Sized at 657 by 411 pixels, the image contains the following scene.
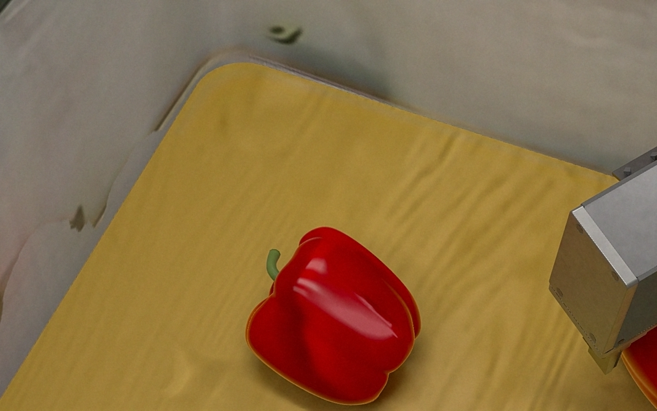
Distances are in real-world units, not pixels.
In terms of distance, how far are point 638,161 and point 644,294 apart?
0.373 ft

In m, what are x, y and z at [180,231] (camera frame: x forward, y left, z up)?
(1.202, 0.082, -0.014)

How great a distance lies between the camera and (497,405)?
1129 millimetres

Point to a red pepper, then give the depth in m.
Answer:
[347, 295], 1.079 m

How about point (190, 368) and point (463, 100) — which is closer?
point (190, 368)

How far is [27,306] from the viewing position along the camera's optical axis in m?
1.17

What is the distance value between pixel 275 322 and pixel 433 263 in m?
0.13

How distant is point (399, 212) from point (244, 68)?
14.0cm

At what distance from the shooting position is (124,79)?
1188 millimetres

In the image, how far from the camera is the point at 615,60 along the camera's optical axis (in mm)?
1140

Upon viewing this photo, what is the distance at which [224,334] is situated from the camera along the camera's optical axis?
45.61 inches

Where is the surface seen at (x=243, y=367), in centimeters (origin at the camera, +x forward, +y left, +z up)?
(114.5, 4.5, -8.5)

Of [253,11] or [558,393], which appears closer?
[558,393]

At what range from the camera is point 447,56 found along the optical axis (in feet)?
3.94

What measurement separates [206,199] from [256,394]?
134 millimetres

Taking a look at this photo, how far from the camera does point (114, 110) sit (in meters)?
1.19

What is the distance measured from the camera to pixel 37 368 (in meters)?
1.15

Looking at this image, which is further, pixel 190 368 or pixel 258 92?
pixel 258 92
